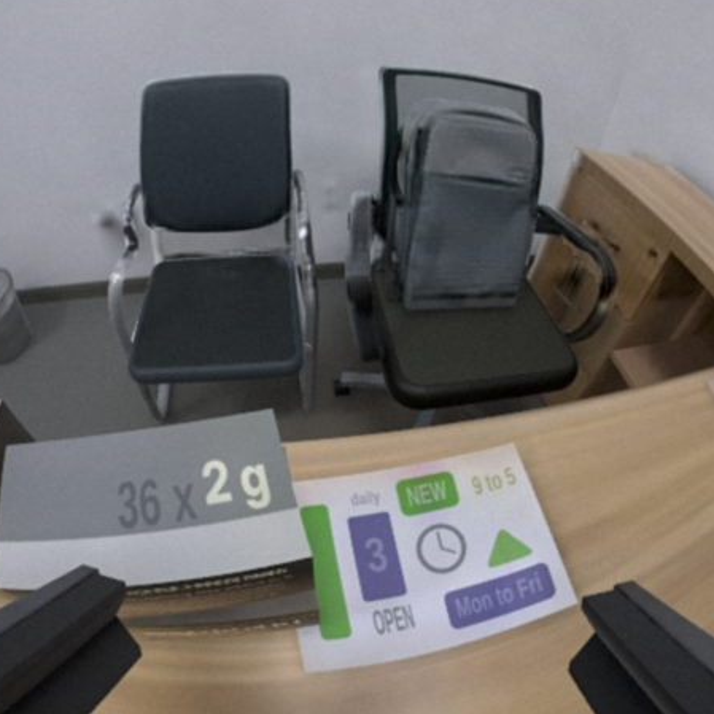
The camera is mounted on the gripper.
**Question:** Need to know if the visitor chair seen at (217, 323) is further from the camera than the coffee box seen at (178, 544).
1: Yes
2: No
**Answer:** 1: Yes

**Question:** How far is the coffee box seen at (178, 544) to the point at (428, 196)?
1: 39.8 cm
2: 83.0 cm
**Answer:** 2: 83.0 cm

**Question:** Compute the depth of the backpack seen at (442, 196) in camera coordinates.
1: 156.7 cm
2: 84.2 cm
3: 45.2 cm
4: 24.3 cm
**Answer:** 2: 84.2 cm

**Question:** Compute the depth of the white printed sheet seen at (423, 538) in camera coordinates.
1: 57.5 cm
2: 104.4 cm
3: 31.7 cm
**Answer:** 3: 31.7 cm

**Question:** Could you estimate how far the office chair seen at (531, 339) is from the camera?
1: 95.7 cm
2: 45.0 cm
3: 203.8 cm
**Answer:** 1: 95.7 cm

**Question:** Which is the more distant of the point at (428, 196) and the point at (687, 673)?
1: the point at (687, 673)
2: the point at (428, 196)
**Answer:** 2: the point at (428, 196)

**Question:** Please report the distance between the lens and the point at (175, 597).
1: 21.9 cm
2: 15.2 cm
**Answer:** 2: 15.2 cm

